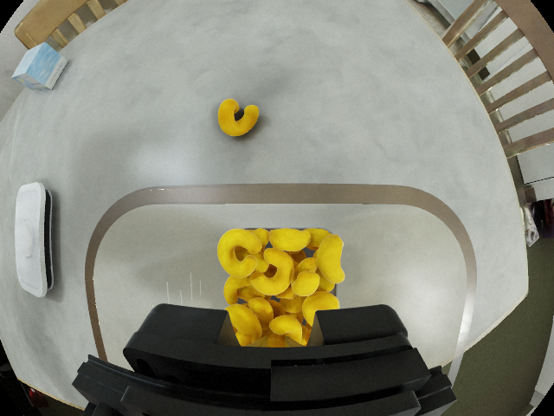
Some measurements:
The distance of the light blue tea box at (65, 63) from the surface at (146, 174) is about 38.1 cm.
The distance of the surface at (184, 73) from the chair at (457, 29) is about 71.5 cm.
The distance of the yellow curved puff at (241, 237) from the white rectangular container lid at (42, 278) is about 29.6 cm.
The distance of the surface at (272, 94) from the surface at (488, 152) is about 27.7 cm.
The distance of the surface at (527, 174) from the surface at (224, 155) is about 187.1 cm.
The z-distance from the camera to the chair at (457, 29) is 34.0 cm.
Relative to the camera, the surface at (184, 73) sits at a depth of 21.5 cm.
